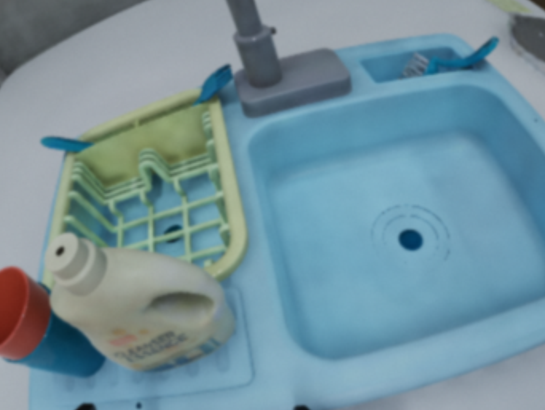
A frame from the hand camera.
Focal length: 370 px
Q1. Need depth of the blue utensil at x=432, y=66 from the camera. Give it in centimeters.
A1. Estimated at 26.5 cm.

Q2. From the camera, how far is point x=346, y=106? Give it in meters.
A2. The depth is 0.259 m.

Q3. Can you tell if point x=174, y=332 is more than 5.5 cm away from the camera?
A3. Yes

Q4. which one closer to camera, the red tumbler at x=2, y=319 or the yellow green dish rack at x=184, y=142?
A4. It's the red tumbler.

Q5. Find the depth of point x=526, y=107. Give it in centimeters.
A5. 22.9 cm.

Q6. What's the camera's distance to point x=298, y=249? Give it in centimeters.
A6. Close to 25.7 cm.

